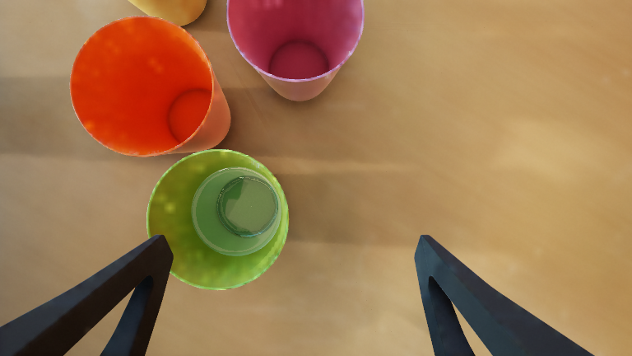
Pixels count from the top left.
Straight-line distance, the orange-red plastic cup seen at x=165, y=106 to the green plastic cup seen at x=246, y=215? approx. 11.5 cm
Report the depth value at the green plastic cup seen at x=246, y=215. approx. 19.7 cm
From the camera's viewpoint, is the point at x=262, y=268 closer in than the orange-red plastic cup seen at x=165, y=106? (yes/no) yes
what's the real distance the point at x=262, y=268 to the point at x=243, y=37 approx. 14.0 cm
